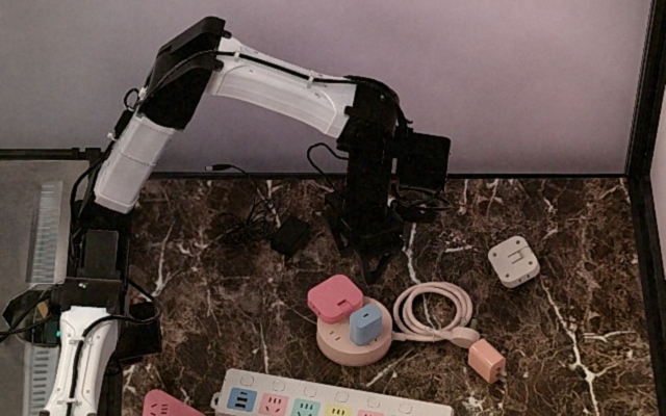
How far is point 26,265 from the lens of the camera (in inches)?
126.43

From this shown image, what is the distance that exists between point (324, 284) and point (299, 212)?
0.589 ft

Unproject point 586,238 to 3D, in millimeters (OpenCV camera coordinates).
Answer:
(353, 43, 3267)

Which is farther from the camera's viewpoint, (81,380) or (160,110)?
(160,110)

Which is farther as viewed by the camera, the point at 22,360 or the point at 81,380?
the point at 22,360

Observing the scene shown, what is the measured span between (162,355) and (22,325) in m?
0.209

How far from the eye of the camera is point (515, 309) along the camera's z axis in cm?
318.1

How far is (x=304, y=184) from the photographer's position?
3.326m

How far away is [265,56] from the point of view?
9.468 feet

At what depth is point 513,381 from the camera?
3100mm

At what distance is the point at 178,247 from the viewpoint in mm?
3244

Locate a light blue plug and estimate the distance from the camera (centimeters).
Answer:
(363, 317), 307.6 centimeters

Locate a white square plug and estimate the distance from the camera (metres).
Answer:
(512, 269), 3.200 metres

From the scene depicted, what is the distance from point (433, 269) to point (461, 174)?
0.738 ft

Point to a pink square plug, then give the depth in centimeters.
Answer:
[346, 302], 312.9 centimeters

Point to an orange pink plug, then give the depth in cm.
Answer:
(494,365), 306.8 cm

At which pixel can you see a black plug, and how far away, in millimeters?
(301, 230), 3233 millimeters

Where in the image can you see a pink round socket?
(338, 334)

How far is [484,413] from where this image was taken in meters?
3.064

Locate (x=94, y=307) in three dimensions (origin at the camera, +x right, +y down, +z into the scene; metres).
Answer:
(-0.280, 0.116, 2.745)

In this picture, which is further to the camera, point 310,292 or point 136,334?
point 310,292

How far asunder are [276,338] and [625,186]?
56.7cm

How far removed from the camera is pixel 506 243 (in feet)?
10.582
